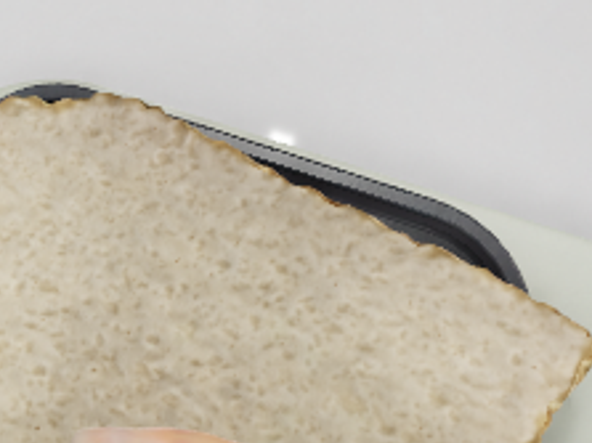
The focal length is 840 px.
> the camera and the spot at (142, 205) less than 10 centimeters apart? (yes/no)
no
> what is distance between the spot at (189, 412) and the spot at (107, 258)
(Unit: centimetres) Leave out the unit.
3.5
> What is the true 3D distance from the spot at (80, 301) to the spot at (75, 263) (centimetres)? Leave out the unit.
0.8
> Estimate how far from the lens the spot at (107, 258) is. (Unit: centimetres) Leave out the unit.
16.5
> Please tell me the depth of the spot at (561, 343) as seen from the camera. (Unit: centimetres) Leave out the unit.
15.6
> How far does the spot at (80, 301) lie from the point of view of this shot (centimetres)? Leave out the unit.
16.2
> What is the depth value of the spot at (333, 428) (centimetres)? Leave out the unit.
15.3
